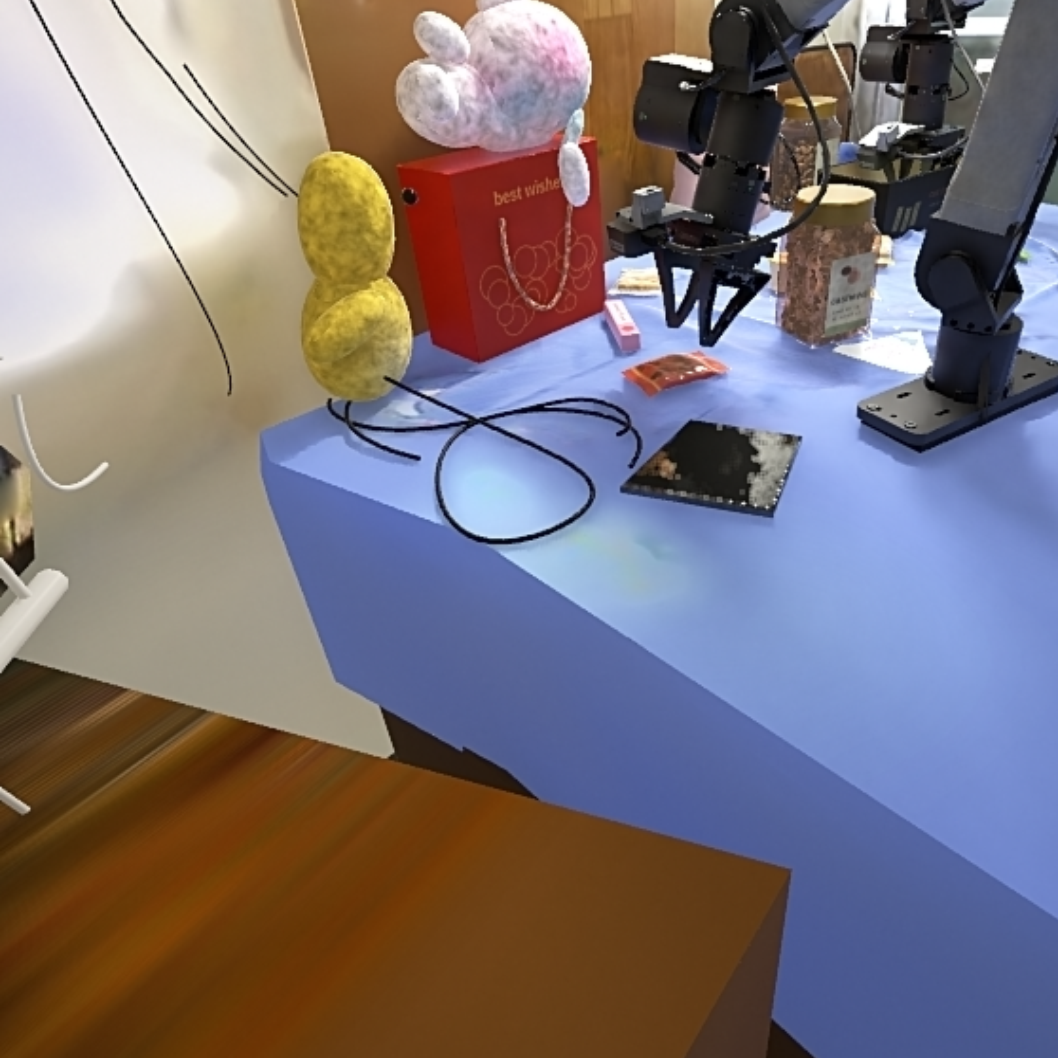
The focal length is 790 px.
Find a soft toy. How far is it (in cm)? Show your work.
Position in the image: (344, 253)
Edges: (350, 155), (358, 401)
Apparent size = √((358 - 350)² + (401 - 155)²) = 246 px
Physical size ≈ 21.1 cm
Distance = focal length · physical size / apparent size = 790 · 21.1 / 246 = 67.8 cm
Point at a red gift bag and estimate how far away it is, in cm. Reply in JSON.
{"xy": [456, 298], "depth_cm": 79.8}
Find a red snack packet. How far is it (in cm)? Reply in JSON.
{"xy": [675, 374], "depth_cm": 75.2}
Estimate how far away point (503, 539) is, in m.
0.560
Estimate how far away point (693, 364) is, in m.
0.763
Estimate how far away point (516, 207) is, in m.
0.783
